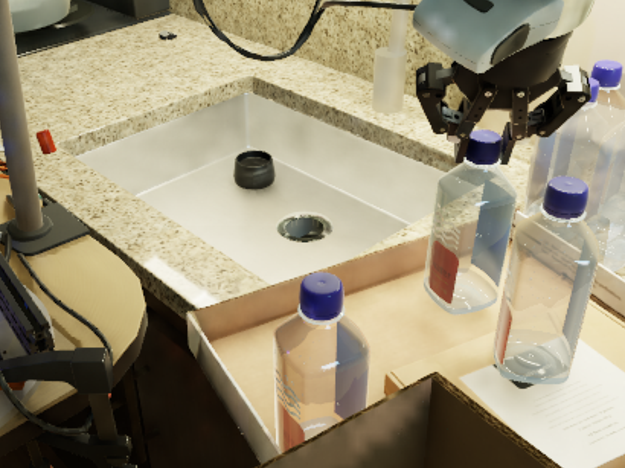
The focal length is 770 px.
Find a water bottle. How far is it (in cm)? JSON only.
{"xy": [458, 214], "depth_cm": 69.8}
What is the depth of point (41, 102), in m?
1.291
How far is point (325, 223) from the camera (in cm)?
119.9
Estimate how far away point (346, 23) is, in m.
1.286
